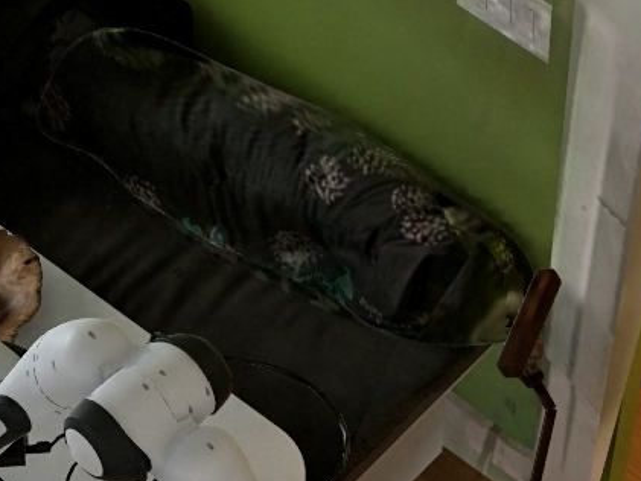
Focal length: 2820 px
Measured in 3D, the distance from the bolster cushion near <264, 156> to pixel <227, 413> is 0.5 m.
From the look of it, pixel <148, 6> is 4.8 m from the camera.
The range from the camera to pixel <382, 3> is 4.3 m.
